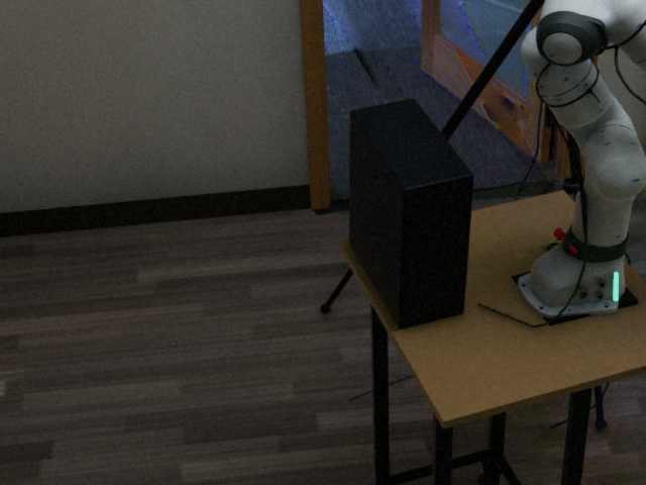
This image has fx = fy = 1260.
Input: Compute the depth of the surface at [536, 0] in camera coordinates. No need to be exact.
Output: 3.0 m
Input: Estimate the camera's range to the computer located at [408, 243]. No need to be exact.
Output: 2.4 m
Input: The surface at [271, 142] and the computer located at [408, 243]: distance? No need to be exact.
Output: 1.8 m
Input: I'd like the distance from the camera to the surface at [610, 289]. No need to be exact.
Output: 2.6 m
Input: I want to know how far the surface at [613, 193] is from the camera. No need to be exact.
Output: 2.3 m
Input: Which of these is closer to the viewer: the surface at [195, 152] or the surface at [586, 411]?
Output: The surface at [586, 411]
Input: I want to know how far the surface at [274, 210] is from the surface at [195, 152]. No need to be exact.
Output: 0.4 m
